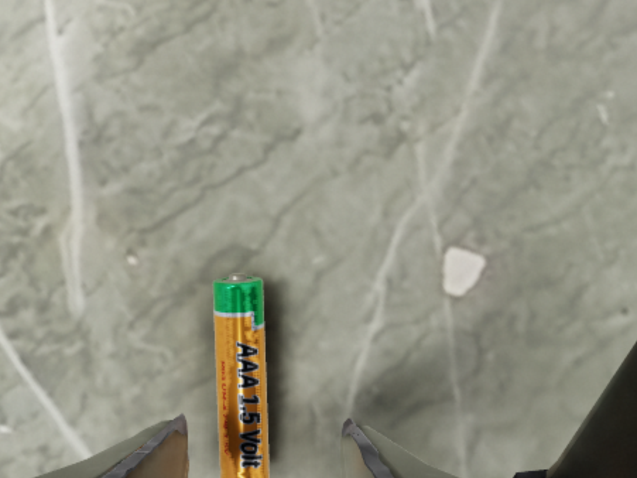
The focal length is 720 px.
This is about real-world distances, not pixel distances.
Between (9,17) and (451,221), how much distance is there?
0.101m

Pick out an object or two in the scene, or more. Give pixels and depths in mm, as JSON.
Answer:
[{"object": "orange battery", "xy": [235, 348], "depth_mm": 143}]

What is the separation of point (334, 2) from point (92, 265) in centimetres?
7.5

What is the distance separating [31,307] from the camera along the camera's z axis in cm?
15.0

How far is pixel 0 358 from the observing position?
151 mm

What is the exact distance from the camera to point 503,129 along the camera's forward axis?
0.151m

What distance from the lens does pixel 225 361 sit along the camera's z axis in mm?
144

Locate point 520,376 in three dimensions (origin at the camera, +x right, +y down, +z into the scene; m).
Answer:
(0.043, 0.029, 0.157)

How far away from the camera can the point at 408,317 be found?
0.507 feet

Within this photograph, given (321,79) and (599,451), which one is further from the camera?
(321,79)

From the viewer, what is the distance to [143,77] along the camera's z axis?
5.76 inches

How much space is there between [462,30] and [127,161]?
75 mm

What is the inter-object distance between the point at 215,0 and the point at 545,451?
11.9 centimetres

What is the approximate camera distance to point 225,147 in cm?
14.9

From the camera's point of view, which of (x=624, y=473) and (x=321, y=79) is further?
(x=321, y=79)

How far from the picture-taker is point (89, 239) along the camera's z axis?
0.490ft

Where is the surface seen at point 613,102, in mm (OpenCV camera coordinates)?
(62, -29, 152)
